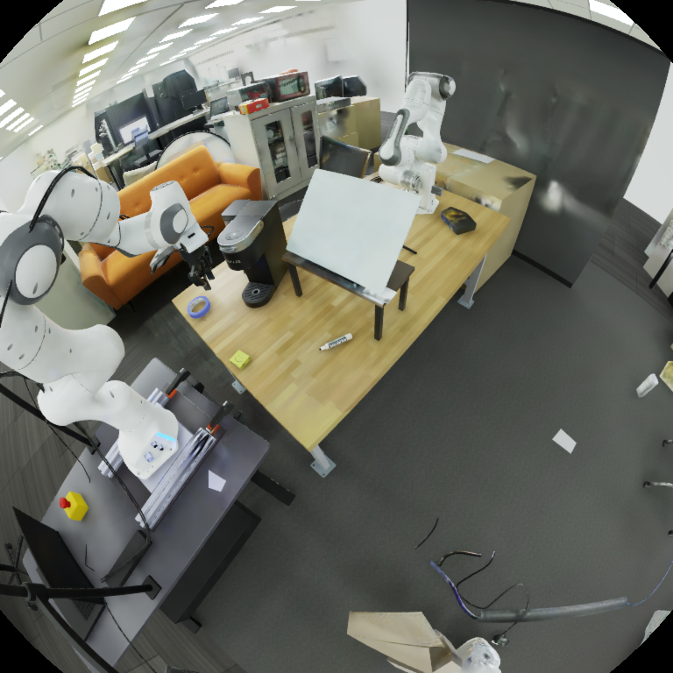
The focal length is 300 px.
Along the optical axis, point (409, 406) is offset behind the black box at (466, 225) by two hundred ninety-three millimetres.
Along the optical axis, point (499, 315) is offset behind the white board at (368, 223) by one thousand forty-nine millimetres.
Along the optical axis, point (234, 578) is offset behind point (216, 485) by three hundred fifty-four millimetres.
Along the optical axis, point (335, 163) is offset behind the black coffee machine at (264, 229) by eight hundred seventeen millimetres.
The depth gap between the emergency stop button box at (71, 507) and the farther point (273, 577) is four hundred eighty-five millimetres.
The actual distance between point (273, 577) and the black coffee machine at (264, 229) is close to one thousand five hundred seventeen millimetres.
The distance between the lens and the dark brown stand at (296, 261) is nine hundred thirty-nine millimetres.
